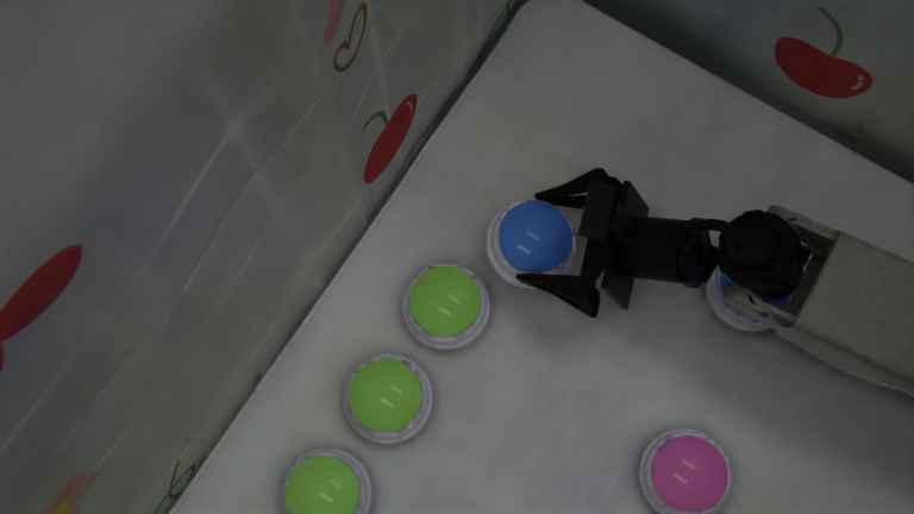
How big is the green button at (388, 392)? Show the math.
Actual size ≈ 8.6 cm
Edges: (388, 354), (388, 443)
Size in pixels = 443 - 354 = 89 px
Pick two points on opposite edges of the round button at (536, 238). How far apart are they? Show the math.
Actual size ≈ 8.4 cm
Edges: (490, 260), (570, 223)
Size in pixels = √((570 - 490)² + (260 - 223)²) = 88 px
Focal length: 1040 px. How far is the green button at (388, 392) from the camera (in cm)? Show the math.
Distance = focal length · actual size / size in pixels = 1040 · 8.6 / 89 = 100.5 cm
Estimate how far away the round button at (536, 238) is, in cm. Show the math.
Distance = focal length · actual size / size in pixels = 1040 · 8.4 / 88 = 99.3 cm
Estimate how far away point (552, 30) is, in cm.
112.9
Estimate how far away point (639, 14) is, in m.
1.16
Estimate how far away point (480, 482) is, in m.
1.01
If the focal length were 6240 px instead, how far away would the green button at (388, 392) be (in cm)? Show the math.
Distance = focal length · actual size / size in pixels = 6240 · 8.6 / 89 = 603.0 cm
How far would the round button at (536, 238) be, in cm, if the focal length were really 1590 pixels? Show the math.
Distance = focal length · actual size / size in pixels = 1590 · 8.4 / 88 = 151.8 cm
